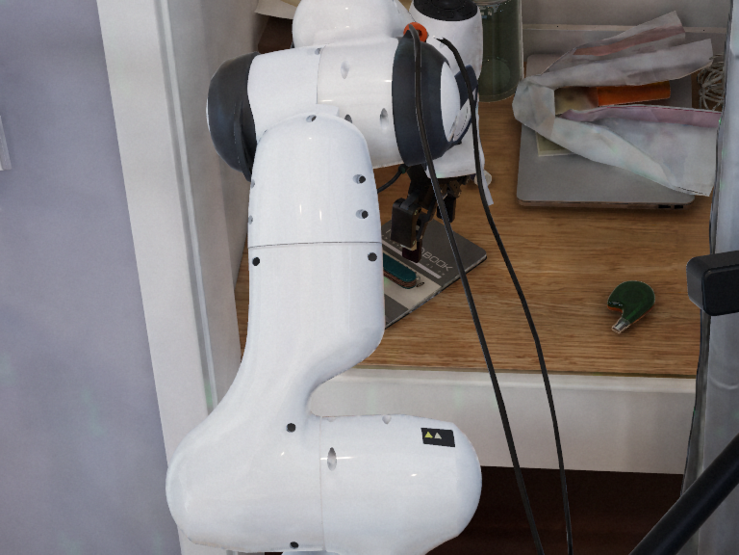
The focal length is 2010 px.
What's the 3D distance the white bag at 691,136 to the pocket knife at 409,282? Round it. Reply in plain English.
Best guess: 0.4 m.
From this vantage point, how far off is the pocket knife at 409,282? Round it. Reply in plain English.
2.4 m.
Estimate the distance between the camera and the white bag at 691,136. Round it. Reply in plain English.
Somewhere near 2.5 m.
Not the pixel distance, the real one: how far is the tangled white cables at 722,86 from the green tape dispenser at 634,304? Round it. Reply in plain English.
About 0.4 m.
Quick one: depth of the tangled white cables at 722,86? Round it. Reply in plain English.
Close to 2.6 m.
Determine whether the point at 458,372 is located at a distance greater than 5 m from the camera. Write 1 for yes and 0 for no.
0
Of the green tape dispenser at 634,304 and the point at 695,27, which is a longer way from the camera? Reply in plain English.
The point at 695,27 is further.
